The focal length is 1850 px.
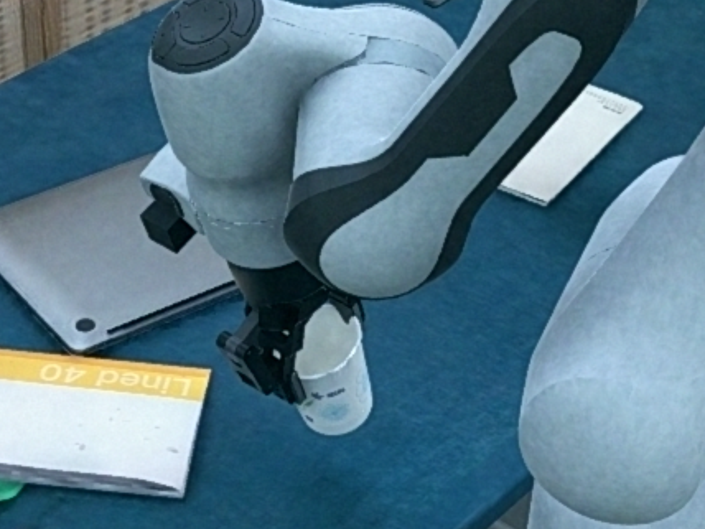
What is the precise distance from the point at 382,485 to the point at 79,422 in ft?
0.768

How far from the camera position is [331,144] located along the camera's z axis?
3.347 feet

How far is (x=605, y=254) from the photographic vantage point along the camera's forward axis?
97.6 centimetres

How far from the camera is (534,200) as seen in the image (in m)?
1.689

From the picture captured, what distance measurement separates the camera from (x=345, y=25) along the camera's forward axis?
3.479 feet

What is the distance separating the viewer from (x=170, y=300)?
152.6cm

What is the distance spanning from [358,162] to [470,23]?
983 mm

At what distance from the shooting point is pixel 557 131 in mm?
1774

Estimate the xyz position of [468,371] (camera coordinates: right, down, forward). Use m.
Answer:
(0.094, 0.087, 1.495)

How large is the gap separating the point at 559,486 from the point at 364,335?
24.31 inches

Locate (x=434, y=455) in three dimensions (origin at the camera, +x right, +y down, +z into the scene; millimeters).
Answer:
(62, 146, 1412)

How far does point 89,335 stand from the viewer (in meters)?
1.486

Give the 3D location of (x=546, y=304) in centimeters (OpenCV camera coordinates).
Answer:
(16.4, 3.4, 157.2)

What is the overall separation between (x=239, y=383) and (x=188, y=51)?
18.91 inches

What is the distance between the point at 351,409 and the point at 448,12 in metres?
0.754

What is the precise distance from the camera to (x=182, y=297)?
1.531 meters

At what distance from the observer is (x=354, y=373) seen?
1.302m
